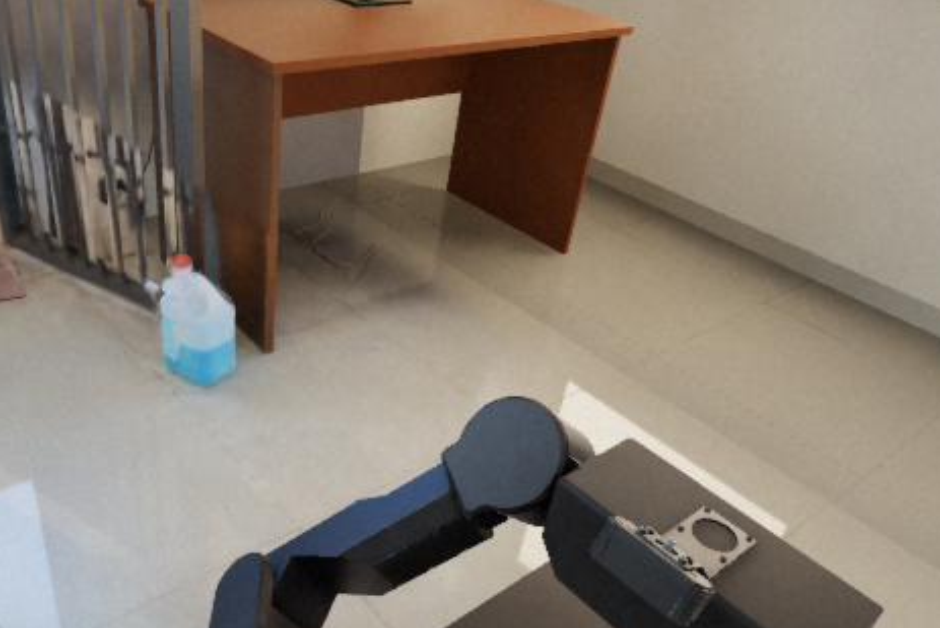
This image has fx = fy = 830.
the light blue plastic container at (210,340) longest visible dimension: 0.3 m
